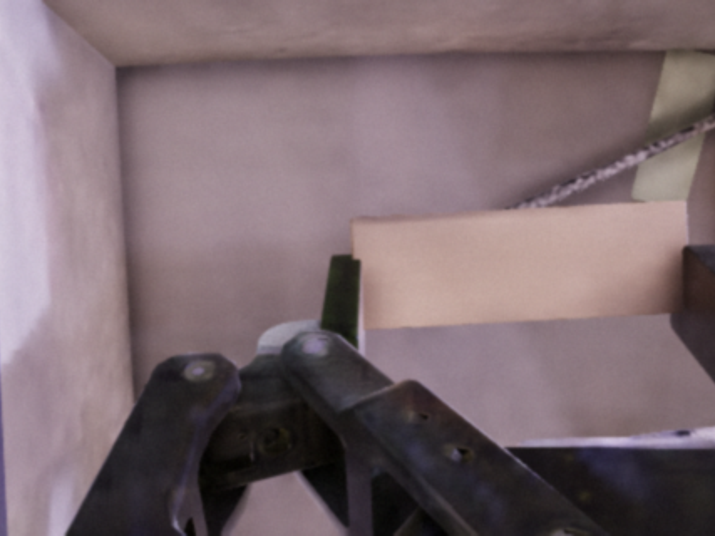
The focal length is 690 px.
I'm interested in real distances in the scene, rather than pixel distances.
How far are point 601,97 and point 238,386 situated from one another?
0.18 meters

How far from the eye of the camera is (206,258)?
239 millimetres

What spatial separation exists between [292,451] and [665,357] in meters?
0.18

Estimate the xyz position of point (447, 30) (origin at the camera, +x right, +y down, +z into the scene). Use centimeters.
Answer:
(2.9, -7.5, 22.1)

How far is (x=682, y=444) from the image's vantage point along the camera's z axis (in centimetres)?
9.5

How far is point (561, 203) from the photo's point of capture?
24.4cm

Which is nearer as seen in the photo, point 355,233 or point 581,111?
point 355,233

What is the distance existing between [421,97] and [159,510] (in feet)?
0.61

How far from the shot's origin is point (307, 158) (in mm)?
239

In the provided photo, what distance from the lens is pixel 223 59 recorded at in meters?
0.23

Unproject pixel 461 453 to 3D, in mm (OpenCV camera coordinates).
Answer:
(13, 23, 86)

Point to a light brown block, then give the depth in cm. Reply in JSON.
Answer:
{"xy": [473, 272], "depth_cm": 15.5}

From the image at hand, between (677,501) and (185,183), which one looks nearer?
(677,501)

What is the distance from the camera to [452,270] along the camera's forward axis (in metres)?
0.15

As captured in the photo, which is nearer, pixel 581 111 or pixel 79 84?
pixel 79 84

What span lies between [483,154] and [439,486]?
0.580ft

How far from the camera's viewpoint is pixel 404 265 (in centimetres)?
15.4

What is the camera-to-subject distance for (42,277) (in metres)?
0.17
